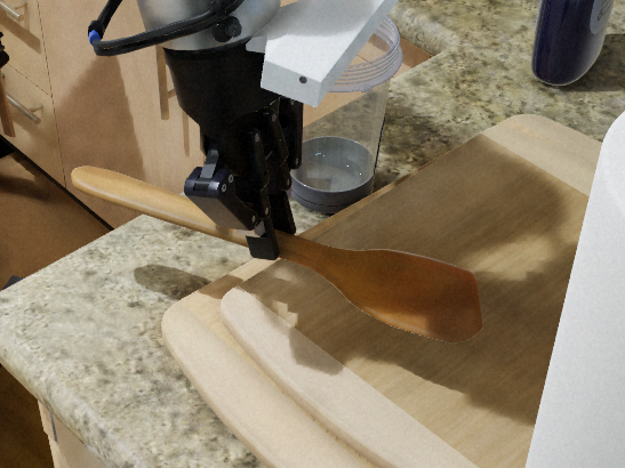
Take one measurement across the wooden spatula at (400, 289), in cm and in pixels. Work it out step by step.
Physical size ≈ 15.0 cm
Edge pixels: (280, 255), (480, 312)
Size in the image = √((480 - 280)² + (312 - 255)²) = 208 px
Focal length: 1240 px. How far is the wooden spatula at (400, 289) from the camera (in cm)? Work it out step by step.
Distance from the camera = focal length × physical size / size in the image = 1240 × 15.0 / 208 = 89.4 cm
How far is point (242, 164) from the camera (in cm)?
82.5
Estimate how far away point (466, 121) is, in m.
1.16
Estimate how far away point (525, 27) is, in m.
1.27
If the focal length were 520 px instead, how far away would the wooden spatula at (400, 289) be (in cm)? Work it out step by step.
Distance from the camera = focal length × physical size / size in the image = 520 × 15.0 / 208 = 37.5 cm
